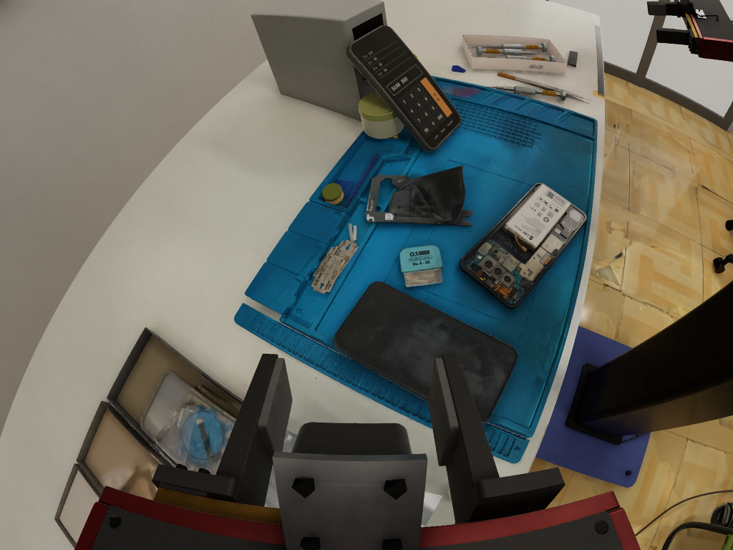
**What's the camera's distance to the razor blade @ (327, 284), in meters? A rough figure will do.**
0.34 m.

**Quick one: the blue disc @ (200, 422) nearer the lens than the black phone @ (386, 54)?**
yes

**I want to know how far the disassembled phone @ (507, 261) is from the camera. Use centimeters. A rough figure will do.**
It's 32 cm away.

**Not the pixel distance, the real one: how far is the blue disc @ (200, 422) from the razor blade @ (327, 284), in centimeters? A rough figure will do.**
Looks like 18 cm.

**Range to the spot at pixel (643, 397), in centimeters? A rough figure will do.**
Approximately 50 cm.

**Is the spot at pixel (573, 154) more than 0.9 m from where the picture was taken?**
no

